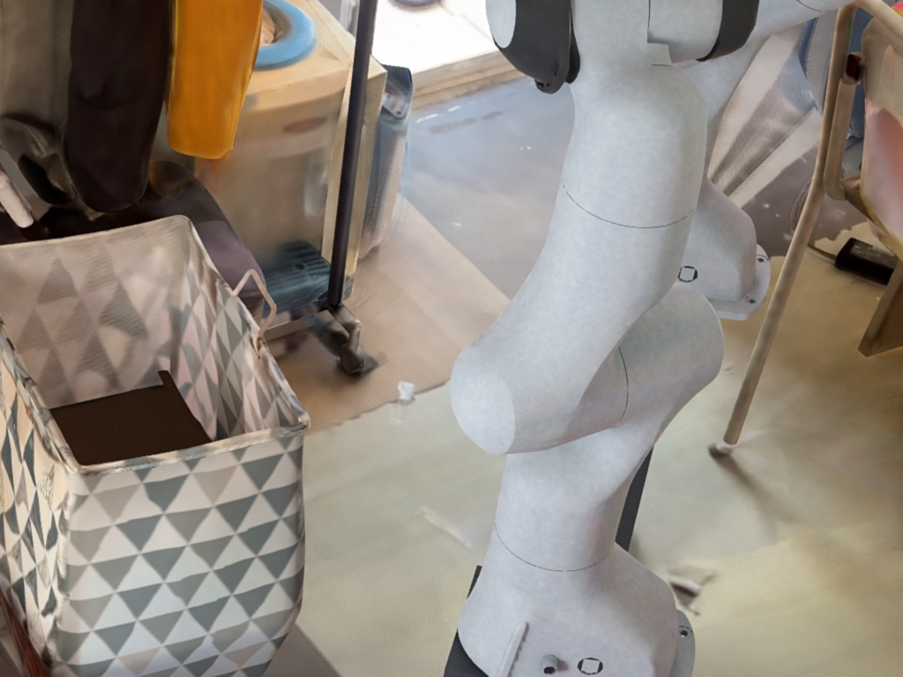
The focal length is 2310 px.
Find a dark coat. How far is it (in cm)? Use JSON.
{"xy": [91, 55], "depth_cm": 251.1}
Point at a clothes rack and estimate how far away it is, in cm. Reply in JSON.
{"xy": [330, 302], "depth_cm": 312.6}
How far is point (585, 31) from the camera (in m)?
1.756
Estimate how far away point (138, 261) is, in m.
2.497
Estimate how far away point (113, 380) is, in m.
2.587
